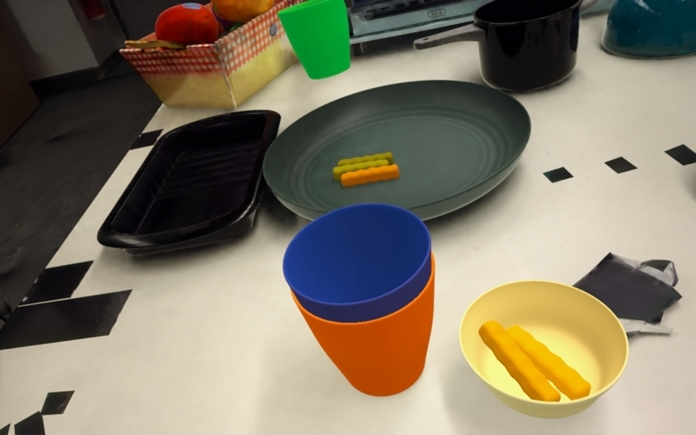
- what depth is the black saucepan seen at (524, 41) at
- 54.2 centimetres
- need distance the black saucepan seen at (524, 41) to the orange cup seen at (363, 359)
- 42.1 centimetres
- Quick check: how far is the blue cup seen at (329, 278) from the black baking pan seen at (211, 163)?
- 33.1 centimetres
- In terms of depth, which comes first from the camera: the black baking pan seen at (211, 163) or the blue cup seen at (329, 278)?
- the blue cup
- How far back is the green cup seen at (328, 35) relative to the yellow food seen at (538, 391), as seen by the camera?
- 29.8 centimetres
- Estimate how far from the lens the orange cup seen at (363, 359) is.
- 26.3 centimetres
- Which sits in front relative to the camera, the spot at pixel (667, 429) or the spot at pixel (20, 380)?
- the spot at pixel (667, 429)
